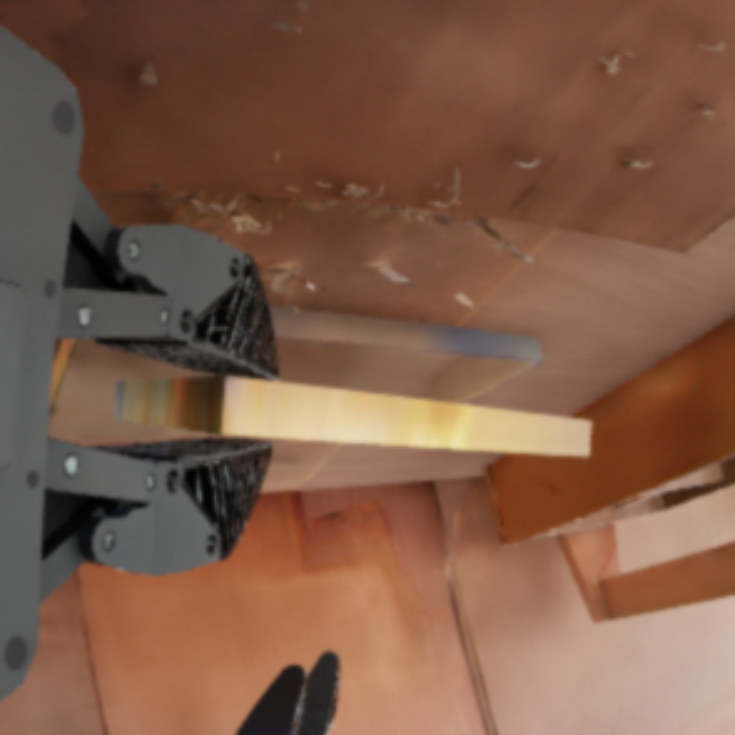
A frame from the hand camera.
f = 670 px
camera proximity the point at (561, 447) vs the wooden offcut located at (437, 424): wooden offcut located at (437, 424)
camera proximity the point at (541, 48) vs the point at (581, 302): point at (541, 48)
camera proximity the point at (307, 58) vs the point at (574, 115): point at (307, 58)
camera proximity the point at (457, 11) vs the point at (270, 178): point at (457, 11)
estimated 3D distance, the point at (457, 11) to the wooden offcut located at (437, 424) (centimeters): 12.6
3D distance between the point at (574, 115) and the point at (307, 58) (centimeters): 8.6
